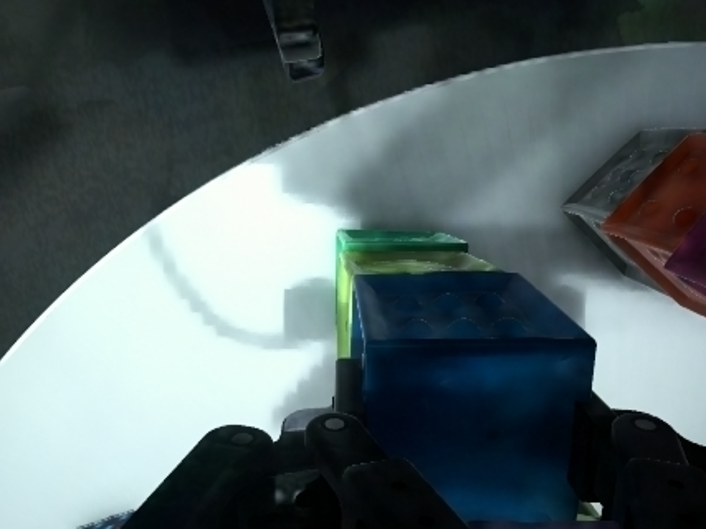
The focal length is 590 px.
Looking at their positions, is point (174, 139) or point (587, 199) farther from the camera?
point (174, 139)

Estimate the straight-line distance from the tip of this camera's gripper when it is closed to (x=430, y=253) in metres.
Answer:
0.09

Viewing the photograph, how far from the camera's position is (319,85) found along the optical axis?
98.6cm

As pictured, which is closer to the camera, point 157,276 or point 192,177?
point 157,276

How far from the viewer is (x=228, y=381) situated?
12.58 inches

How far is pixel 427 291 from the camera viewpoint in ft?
0.58

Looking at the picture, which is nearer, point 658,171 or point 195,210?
point 658,171

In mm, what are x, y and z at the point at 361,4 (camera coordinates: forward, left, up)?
(959, -13, 425)

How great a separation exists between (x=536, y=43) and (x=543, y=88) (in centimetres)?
77.1

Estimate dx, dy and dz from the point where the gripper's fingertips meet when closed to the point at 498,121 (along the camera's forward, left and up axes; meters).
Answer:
(0.124, -0.046, 0.105)

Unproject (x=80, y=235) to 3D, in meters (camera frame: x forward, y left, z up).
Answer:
(1.035, 0.488, 0.052)

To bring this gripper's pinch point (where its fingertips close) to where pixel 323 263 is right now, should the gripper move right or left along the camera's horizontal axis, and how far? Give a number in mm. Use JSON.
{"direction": "left", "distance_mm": 42}

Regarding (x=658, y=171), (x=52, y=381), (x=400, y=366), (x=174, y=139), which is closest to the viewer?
(x=400, y=366)

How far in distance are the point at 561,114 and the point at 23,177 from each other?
989 mm

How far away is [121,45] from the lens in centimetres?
96.4

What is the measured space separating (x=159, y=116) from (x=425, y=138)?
80.9 cm

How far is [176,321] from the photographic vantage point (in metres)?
0.31

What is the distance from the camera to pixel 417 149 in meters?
0.30

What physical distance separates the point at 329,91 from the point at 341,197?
0.74m

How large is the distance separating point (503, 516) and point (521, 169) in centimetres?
19.4

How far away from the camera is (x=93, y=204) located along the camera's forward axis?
1.02 meters

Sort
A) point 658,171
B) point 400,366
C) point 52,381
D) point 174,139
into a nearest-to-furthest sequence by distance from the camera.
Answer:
point 400,366, point 658,171, point 52,381, point 174,139

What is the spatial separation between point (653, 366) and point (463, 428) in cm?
23.1

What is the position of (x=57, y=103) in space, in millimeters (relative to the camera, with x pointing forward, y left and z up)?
(982, 503, 274)

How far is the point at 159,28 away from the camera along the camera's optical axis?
0.96m

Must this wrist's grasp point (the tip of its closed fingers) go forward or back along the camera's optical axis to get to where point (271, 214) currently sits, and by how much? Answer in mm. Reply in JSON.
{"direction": "forward", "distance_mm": 130}

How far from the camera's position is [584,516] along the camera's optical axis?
295 mm
